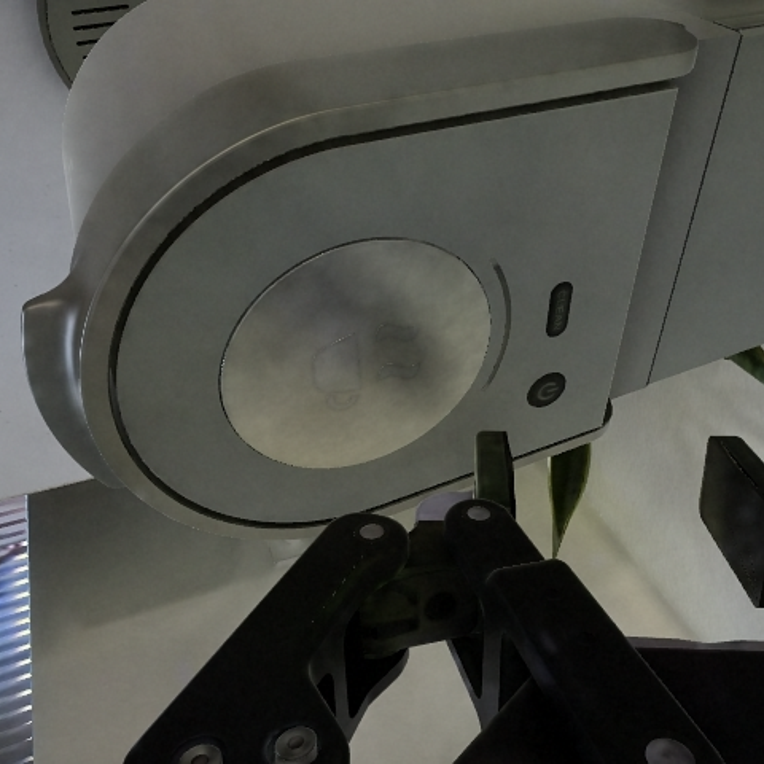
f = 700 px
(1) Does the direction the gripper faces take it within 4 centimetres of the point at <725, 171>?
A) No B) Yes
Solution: A) No
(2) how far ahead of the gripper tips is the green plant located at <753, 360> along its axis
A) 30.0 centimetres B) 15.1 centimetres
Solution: B) 15.1 centimetres
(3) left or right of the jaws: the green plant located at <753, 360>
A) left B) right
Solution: B) right
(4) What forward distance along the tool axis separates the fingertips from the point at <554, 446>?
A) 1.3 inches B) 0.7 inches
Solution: A) 1.3 inches
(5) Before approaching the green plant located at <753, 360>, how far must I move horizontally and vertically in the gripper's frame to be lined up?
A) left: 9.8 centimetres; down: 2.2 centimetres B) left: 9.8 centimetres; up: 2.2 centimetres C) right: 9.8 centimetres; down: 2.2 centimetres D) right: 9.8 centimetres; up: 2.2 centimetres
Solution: C) right: 9.8 centimetres; down: 2.2 centimetres
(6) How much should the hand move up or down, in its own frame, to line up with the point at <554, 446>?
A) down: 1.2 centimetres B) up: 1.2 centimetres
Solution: A) down: 1.2 centimetres
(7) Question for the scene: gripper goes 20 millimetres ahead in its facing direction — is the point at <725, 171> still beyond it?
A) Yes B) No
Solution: A) Yes
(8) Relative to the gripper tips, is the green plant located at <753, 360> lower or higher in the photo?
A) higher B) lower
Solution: A) higher
